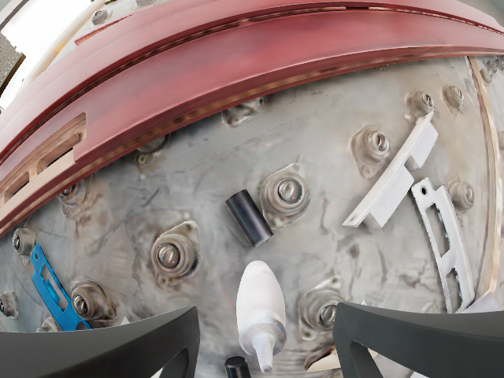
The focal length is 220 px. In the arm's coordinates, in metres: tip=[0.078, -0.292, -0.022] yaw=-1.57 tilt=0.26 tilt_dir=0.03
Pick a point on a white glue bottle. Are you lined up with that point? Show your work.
White glue bottle: at (262, 306)
Where the gripper would land: (267, 318)
Error right in the picture ~ -0.001 m
Error up in the picture ~ 0.004 m
Picture right, in the arm's axes = (cos(yaw), sin(yaw)) = (cos(-1.57), sin(-1.57)) = (0.001, -1.000)
Picture up, in the arm's axes = (-sin(yaw), cos(yaw)) = (1.000, 0.001)
Move = error right * picture right + error up * picture up = -0.001 * (0.001, -1.000) + 0.004 * (1.000, 0.001) = (0.004, 0.001) m
New position = tip + move = (0.078, -0.292) + (0.004, 0.001) = (0.082, -0.291) m
Distance to move = sqrt(0.004**2 + 0.001**2) = 0.004 m
Lined up (within 0.02 m)? 0.004 < 0.02, so yes
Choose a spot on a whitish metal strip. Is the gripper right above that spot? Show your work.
Whitish metal strip: at (386, 191)
Where the gripper would land: (267, 318)
Error right in the picture ~ 0.079 m
Error up in the picture ~ 0.054 m
Picture right, in the arm's axes = (cos(yaw), sin(yaw)) = (cos(-1.57), sin(-1.57)) = (0.001, -1.000)
Picture up, in the arm's axes = (-sin(yaw), cos(yaw)) = (1.000, 0.001)
Move = error right * picture right + error up * picture up = 0.079 * (0.001, -1.000) + 0.054 * (1.000, 0.001) = (0.054, -0.079) m
New position = tip + move = (0.078, -0.292) + (0.054, -0.079) = (0.132, -0.371) m
Distance to move = sqrt(0.054**2 + (-0.079)**2) = 0.096 m
Lined up (within 0.02 m)? 0.096 >= 0.02, so no
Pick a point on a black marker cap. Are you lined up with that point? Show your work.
Black marker cap: at (239, 206)
Where the gripper would land: (267, 318)
Error right in the picture ~ -0.013 m
Error up in the picture ~ 0.046 m
Picture right, in the arm's axes = (cos(yaw), sin(yaw)) = (cos(-1.57), sin(-1.57)) = (0.001, -1.000)
Picture up, in the arm's axes = (-sin(yaw), cos(yaw)) = (1.000, 0.001)
Move = error right * picture right + error up * picture up = -0.013 * (0.001, -1.000) + 0.046 * (1.000, 0.001) = (0.046, 0.013) m
New position = tip + move = (0.078, -0.292) + (0.046, 0.013) = (0.124, -0.279) m
Distance to move = sqrt(0.046**2 + 0.013**2) = 0.048 m
Lined up (within 0.02 m)? 0.048 >= 0.02, so no
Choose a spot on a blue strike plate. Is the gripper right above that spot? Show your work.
Blue strike plate: at (46, 291)
Where the gripper would land: (267, 318)
Error right in the picture ~ -0.182 m
Error up in the picture ~ -0.031 m, after correcting for the viewing angle (in raw pixels, the point is above the landing spot)
Picture right, in the arm's axes = (cos(yaw), sin(yaw)) = (cos(-1.57), sin(-1.57)) = (0.001, -1.000)
Picture up, in the arm's axes = (-sin(yaw), cos(yaw)) = (1.000, 0.001)
Move = error right * picture right + error up * picture up = -0.182 * (0.001, -1.000) + (-0.031) * (1.000, 0.001) = (-0.031, 0.182) m
New position = tip + move = (0.078, -0.292) + (-0.031, 0.182) = (0.047, -0.110) m
Distance to move = sqrt((-0.031)**2 + 0.182**2) = 0.185 m
Lined up (within 0.02 m)? 0.185 >= 0.02, so no
